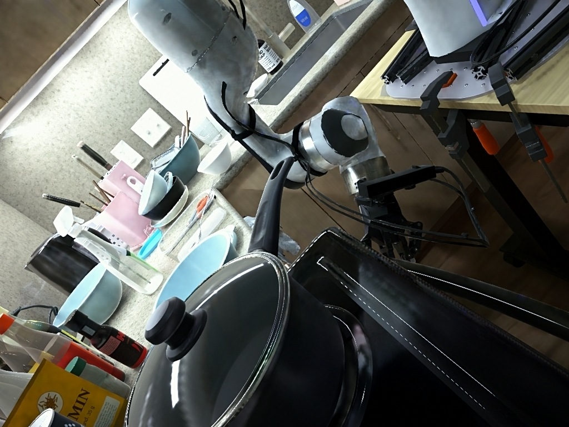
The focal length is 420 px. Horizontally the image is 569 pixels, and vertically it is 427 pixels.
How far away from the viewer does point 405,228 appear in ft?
2.025

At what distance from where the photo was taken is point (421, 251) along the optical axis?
173.6 centimetres

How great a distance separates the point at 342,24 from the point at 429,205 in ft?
2.780

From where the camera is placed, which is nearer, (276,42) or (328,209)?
(328,209)

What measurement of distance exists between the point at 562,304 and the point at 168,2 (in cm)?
127.0

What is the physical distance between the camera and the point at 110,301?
1.106 metres

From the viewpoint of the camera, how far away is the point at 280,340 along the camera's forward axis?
298mm

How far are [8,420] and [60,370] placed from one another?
9.8 centimetres

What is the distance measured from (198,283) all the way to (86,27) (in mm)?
1319

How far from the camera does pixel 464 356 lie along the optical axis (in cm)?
28.9

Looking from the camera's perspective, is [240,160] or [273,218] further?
[240,160]

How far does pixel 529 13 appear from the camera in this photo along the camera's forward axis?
71.1 cm

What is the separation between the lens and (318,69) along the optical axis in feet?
4.269

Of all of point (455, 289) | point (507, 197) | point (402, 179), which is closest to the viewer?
point (455, 289)

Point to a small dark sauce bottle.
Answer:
[125, 351]

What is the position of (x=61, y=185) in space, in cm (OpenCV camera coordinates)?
(-90.8, -11.4, 170.3)

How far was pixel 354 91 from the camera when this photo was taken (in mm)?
1106

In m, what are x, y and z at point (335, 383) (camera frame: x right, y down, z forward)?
(0.040, 0.132, 0.324)
